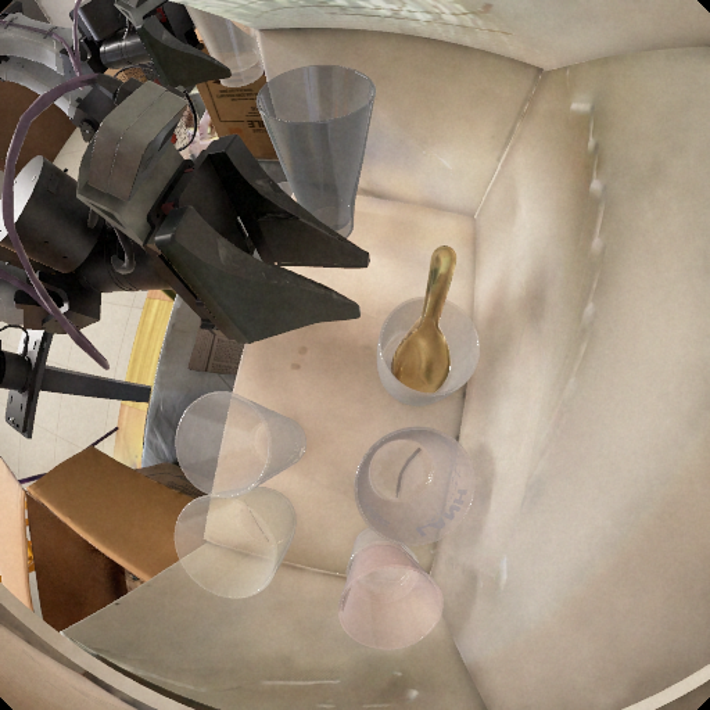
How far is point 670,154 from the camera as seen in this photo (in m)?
0.066

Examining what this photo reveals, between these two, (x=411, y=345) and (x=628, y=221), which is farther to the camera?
(x=411, y=345)

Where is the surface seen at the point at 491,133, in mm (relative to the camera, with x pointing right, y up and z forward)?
(119, 192, 235)

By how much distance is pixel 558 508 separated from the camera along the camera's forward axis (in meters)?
0.117

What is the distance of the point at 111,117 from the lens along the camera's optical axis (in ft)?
0.264

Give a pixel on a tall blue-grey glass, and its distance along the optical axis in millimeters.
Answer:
(327, 108), 231 millimeters

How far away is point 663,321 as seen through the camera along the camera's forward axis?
3.02 inches

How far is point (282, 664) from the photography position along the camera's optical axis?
12.2cm

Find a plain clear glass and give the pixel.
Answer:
[244,440]

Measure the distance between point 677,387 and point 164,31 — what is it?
46.4 centimetres

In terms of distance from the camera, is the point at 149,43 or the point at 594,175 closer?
the point at 594,175

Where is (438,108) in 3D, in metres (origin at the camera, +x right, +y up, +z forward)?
(0.070, 0.204, 0.225)

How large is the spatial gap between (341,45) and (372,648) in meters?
0.410

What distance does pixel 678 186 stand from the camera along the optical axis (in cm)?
6.5

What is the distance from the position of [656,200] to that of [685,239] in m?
0.023

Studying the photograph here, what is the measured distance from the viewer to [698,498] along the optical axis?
0.162 feet

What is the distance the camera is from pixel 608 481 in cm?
9.1

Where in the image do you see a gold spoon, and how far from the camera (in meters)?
(425, 347), 0.278 meters

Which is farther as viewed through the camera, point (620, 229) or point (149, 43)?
point (149, 43)

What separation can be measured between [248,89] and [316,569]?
0.740 m

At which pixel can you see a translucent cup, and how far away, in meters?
(214, 540), 0.227 meters
